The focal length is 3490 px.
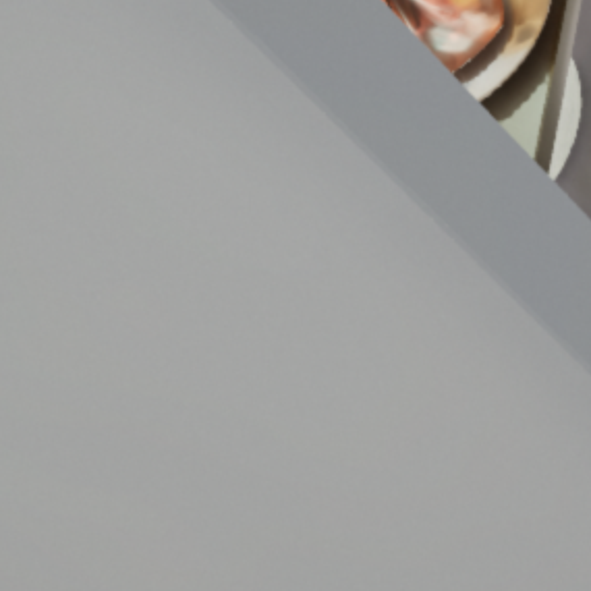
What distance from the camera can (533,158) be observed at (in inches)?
128.28

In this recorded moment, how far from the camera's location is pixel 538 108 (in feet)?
10.78

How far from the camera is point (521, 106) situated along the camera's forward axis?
3297 millimetres

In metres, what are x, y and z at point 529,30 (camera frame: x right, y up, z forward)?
(0.222, 0.252, 3.308)

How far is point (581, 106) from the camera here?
345.3 centimetres

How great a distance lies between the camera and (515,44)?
10.868 feet

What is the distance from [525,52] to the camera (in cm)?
329.4

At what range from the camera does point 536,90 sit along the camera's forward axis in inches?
129.81

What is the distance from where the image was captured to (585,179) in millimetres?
3405

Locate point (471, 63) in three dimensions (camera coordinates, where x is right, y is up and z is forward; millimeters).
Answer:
(169, 223, 3350)

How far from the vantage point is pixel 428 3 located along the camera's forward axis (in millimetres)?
3372
